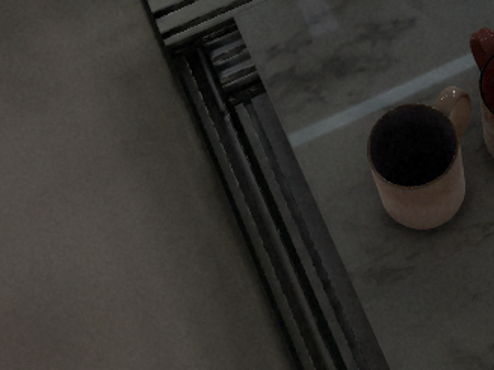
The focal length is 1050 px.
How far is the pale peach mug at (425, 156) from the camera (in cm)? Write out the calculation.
True span ≈ 8.8 cm
Edge pixels: (367, 152), (462, 159)
Span in the image = √((462 - 367)² + (159 - 152)²) = 95 px
Distance from the camera = focal length · true span / span in the image = 1050 · 8.8 / 95 = 97.3 cm
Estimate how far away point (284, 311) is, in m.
1.073
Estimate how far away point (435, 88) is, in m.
1.118
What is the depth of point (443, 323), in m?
1.005
